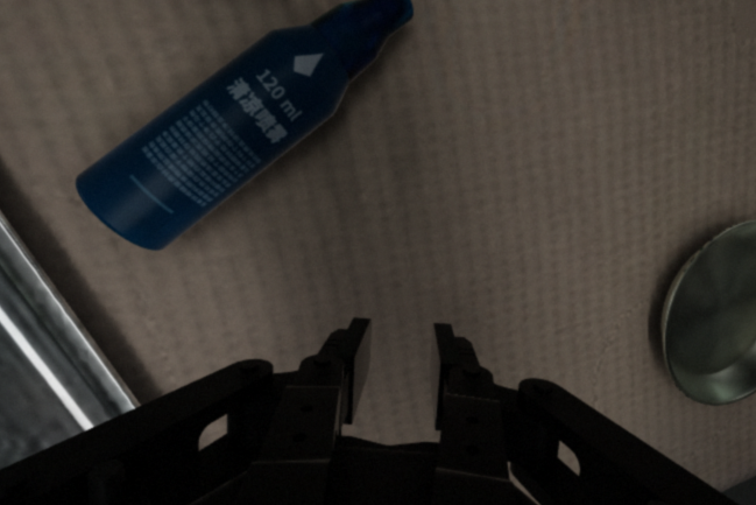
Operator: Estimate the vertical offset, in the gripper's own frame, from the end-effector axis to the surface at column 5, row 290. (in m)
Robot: For the arm to point straight at the surface at column 5, row 290, its up/down shift in the gripper's own frame is 0.015 m up.
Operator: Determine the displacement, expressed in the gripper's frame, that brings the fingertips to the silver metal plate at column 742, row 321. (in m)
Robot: Shift 0.260 m to the right, 0.044 m down and 0.160 m forward.
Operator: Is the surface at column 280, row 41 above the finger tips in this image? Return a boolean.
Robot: True.
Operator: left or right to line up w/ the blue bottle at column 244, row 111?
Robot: Left, that's it.
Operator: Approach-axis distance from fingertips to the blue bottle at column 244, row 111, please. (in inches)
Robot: About 0.7 in, forward only.
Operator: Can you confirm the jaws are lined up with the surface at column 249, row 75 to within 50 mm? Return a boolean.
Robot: false
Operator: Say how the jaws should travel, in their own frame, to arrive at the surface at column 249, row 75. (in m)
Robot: In the end effector's frame, the offset from the fingertips to the surface at column 249, row 75 is 0.059 m to the left, 0.105 m up and 0.019 m forward.
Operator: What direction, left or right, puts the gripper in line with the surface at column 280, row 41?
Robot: Left, as far as I can tell.
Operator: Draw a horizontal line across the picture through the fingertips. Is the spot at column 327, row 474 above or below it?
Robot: The spot at column 327, row 474 appears below the fingertips in the picture.
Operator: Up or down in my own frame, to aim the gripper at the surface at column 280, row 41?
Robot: In the gripper's frame, pointing straight at the surface at column 280, row 41 requires the gripper to move up.
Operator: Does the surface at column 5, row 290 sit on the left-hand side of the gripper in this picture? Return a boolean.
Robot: true
